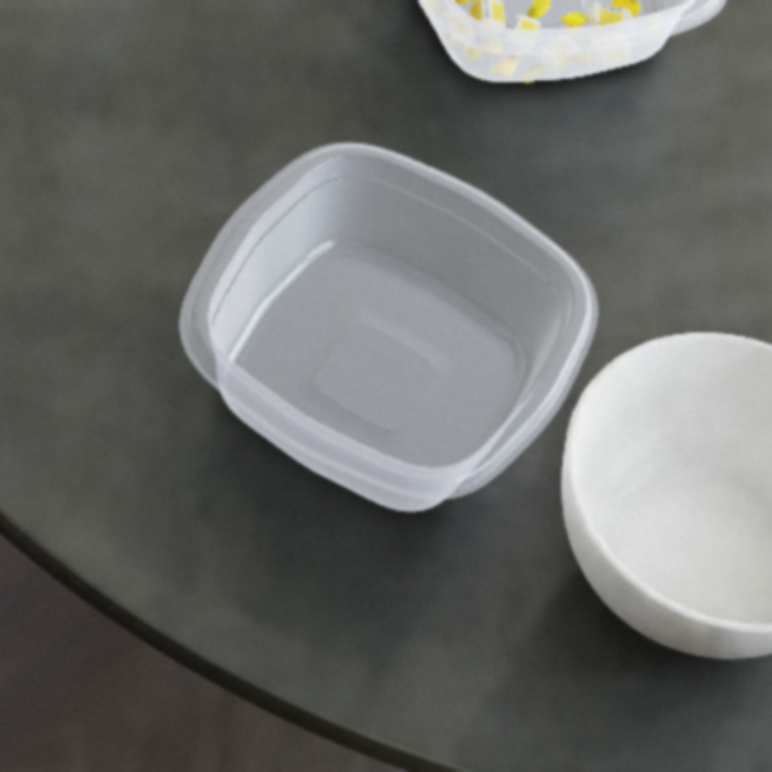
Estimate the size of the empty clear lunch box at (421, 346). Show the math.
Actual size ≈ 18.2 cm
Opposite edges: (228, 218), (544, 428)
Apparent size = √((544 - 228)² + (428 - 218)²) = 379 px
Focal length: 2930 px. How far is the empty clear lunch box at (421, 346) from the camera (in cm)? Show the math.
Depth = focal length × actual size / apparent size = 2930 × 18.2 / 379 = 140.7 cm
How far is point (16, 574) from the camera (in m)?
2.182
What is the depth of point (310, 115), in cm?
151.5
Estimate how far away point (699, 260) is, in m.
1.512
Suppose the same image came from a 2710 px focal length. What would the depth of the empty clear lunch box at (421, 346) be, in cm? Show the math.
Depth = focal length × actual size / apparent size = 2710 × 18.2 / 379 = 130.1 cm
